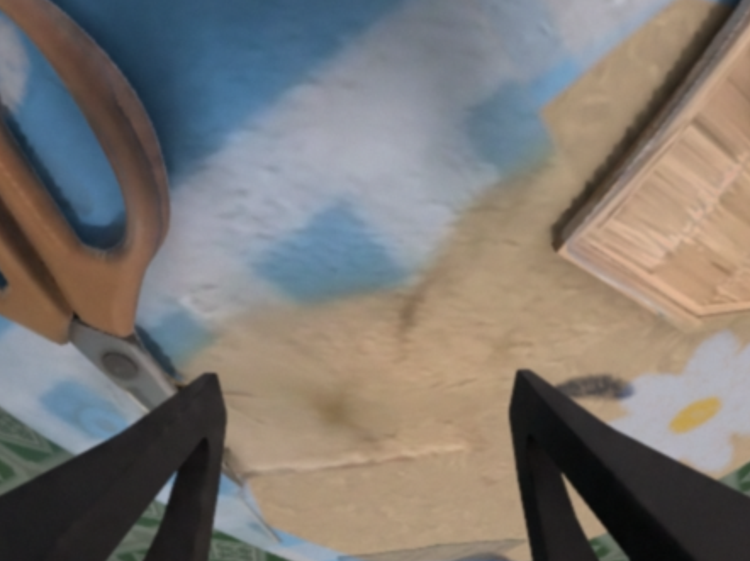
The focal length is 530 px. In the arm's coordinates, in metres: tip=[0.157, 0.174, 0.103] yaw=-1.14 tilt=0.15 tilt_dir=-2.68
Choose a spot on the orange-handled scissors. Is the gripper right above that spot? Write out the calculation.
Orange-handled scissors: at (33, 253)
Spot straight below the gripper: (366, 251)
Error right in the picture ≈ -0.107 m
Error up in the picture ≈ 0.006 m
Picture right, in the arm's axes = (cos(yaw), sin(yaw)) = (cos(-1.14), sin(-1.14)) = (0.418, -0.909)
Picture up, in the arm's axes = (-sin(yaw), cos(yaw)) = (0.909, 0.418)
Move = error right * picture right + error up * picture up = -0.107 * (0.418, -0.909) + 0.006 * (0.909, 0.418) = (-0.039, 0.100) m
New position = tip + move = (0.157, 0.174) + (-0.039, 0.100) = (0.118, 0.274) m
Length of the move = sqrt((-0.039)^2 + 0.100^2) = 0.107 m
Lined up (within 0.02 m)? 0.107 >= 0.02, so no
